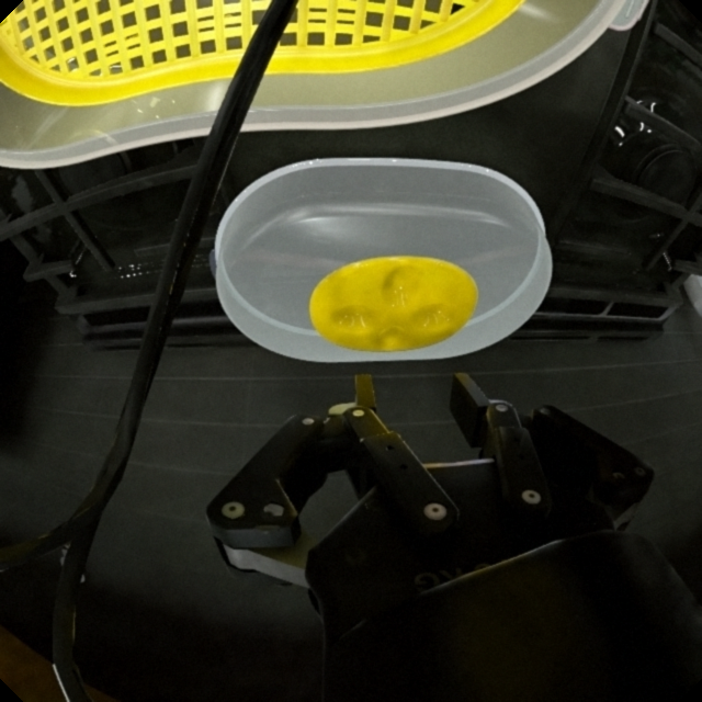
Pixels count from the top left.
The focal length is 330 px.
Quick one: the grate at (176, 169) or the spot at pixel (280, 411), which is farther out from the camera? Tell me briefly.
Answer:
Probably the spot at pixel (280, 411).
Quick one: the spot at pixel (210, 189) or the clear lid at (454, 248), which is farther out from the camera? Tell me briefly.
Answer:
Probably the clear lid at (454, 248).
Quick one: the spot at pixel (2, 404) or the yellow steamer basket at (226, 61), which is farther out from the camera? Tell me briefly.
Answer:
Probably the spot at pixel (2, 404).
Quick one: the spot at pixel (329, 40) or the spot at pixel (158, 582), which is farther out from the camera? Tell me briefly.
Answer:
Probably the spot at pixel (158, 582).
How long would a straight line from the yellow steamer basket at (226, 61) to the clear lid at (454, 248) be, in cm? Answer in a sentence.
Answer:
The distance is about 14 cm.
From where this photo was taken, how far away is the spot at pixel (251, 453), in cm? Tell me briefly.
Answer:
Roughly 29 cm.
What's the distance from my viewpoint to the spot at pixel (54, 272), in cm? Tell me briefly.
Answer:
Maybe 21 cm.
